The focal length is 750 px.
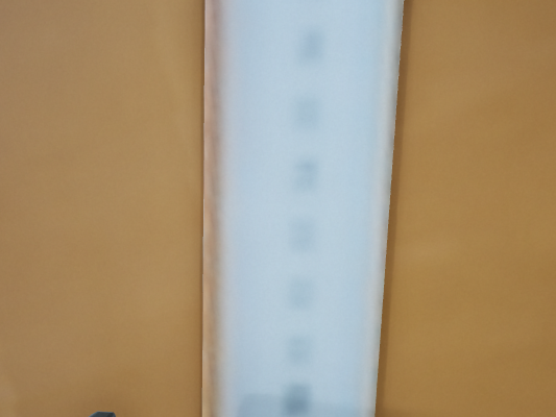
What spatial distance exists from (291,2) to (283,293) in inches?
1.83

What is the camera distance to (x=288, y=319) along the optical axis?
126mm

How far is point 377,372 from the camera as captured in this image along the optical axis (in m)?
0.127

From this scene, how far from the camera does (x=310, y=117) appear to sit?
117 millimetres

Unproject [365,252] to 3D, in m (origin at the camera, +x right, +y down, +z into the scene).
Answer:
(0.014, 0.007, 0.122)

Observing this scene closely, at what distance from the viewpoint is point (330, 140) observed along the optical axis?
118 mm

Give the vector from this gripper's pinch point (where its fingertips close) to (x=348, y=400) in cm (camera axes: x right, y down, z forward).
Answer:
(1.1, -0.4, 1.6)

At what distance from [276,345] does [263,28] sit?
52 millimetres

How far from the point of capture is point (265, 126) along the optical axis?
11.8cm

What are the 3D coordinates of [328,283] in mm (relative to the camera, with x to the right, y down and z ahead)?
(8, 12, 124)

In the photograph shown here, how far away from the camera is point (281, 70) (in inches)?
4.55

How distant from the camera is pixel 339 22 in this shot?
0.373 ft

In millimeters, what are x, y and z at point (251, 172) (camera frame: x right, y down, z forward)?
(-4, -6, 120)

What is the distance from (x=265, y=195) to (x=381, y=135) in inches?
0.82

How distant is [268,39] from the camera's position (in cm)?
11.5

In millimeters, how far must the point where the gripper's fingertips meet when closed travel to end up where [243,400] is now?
18

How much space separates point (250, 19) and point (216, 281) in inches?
1.68

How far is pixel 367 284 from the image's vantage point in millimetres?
124
